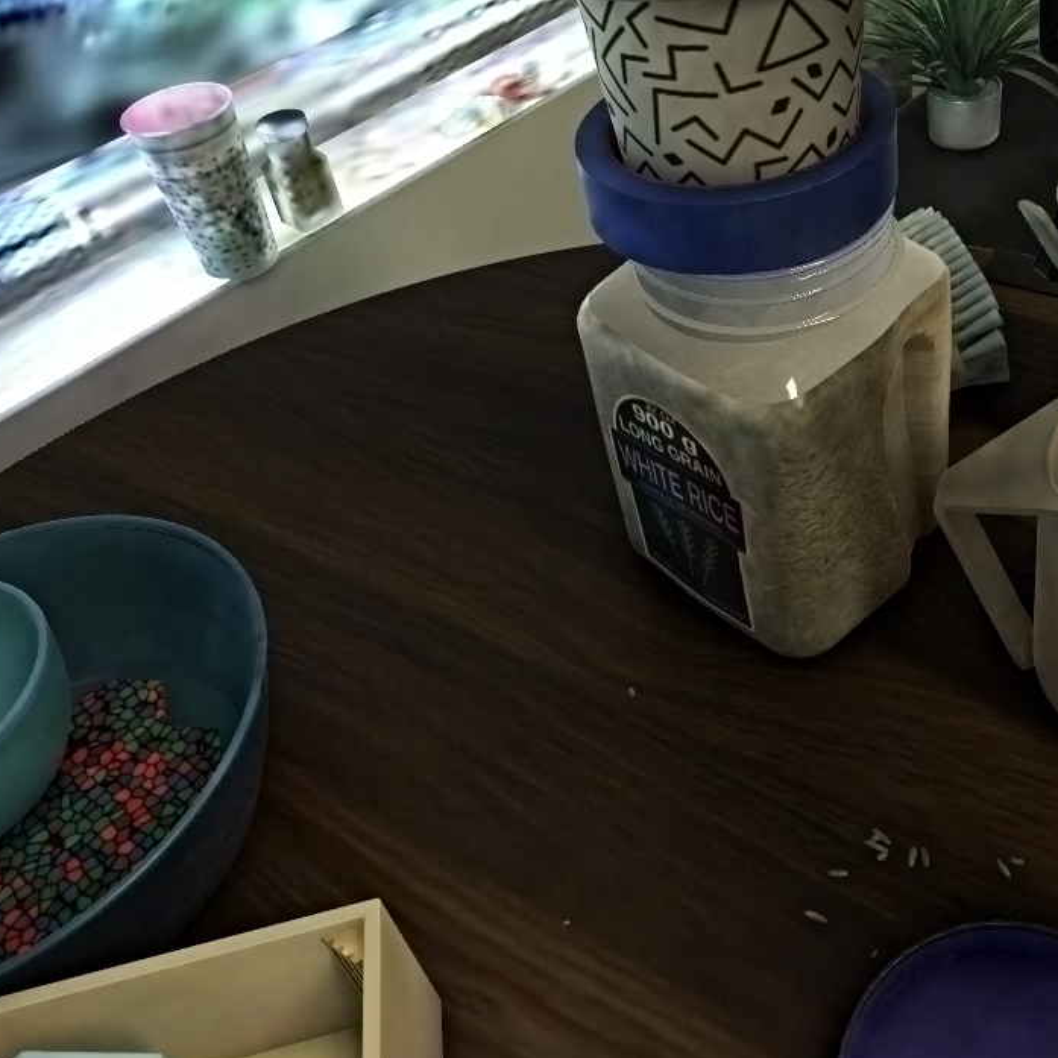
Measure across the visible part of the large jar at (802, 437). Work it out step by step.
Physical span ≈ 12.3 cm
Opposite edges: (614, 483), (948, 403)
Apparent span = √((948 - 614)² + (483 - 403)²) = 343 px
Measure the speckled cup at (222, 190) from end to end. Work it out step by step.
Physical span ≈ 16.9 cm
Opposite edges: (164, 89), (268, 268)
Apparent span = √((268 - 164)² + (268 - 89)²) = 207 px
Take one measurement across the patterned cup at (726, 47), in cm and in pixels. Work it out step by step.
Physical span ≈ 7.4 cm
Opposite edges: (596, 66), (863, 28)
Apparent span = √((863 - 596)² + (66 - 28)²) = 270 px
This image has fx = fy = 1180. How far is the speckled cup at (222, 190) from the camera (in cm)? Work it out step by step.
Depth = focal length × physical span / apparent span = 1180 × 16.9 / 207 = 96.3 cm
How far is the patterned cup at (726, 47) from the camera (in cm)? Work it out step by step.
Depth = focal length × physical span / apparent span = 1180 × 7.4 / 270 = 32.3 cm
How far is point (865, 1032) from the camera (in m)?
0.317
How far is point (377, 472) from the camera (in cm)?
52.1
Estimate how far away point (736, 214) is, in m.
0.322
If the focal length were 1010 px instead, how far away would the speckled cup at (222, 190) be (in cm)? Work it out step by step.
Depth = focal length × physical span / apparent span = 1010 × 16.9 / 207 = 82.5 cm
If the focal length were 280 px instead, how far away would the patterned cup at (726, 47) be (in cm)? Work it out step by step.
Depth = focal length × physical span / apparent span = 280 × 7.4 / 270 = 7.7 cm
